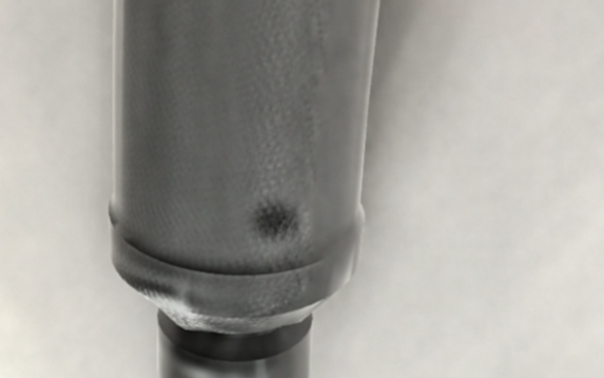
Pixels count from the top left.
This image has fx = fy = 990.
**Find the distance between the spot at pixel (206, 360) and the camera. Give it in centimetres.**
The spot at pixel (206, 360) sits about 13.8 cm away.

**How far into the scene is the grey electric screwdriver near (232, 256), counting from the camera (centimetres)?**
It's roughly 12.4 cm from the lens.

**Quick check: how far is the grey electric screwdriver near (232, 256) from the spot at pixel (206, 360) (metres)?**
Best guess: 0.021 m.

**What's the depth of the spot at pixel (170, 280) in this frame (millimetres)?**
The camera is 127 mm from the spot at pixel (170, 280).

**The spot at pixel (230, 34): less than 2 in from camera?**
No

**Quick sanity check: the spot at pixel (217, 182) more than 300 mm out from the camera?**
No

